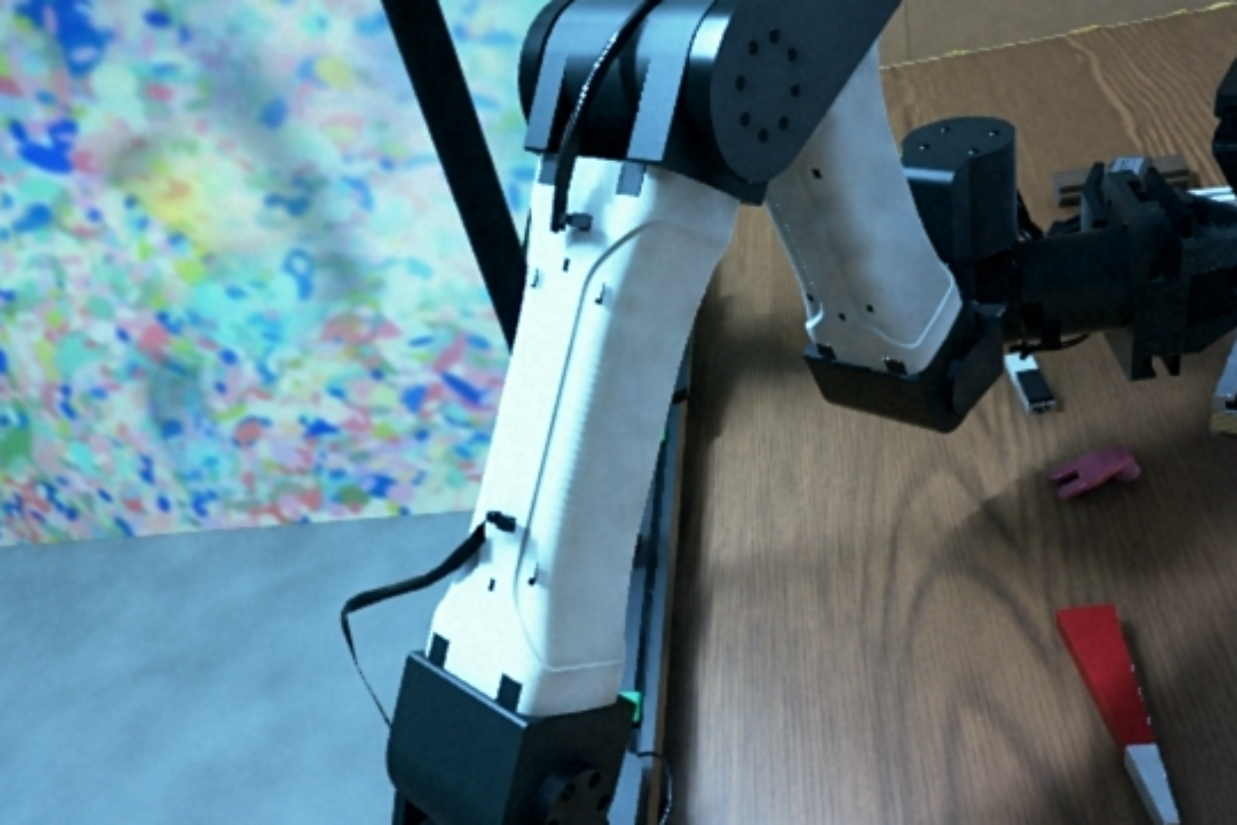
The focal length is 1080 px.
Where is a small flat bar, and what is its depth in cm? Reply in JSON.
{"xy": [1038, 390], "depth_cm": 72.1}
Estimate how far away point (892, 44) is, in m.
1.272
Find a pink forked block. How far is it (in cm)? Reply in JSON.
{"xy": [1109, 464], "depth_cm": 64.4}
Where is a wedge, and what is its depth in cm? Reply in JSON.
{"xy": [1139, 750], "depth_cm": 49.6}
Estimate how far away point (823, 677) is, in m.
0.590
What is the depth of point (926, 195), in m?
0.544
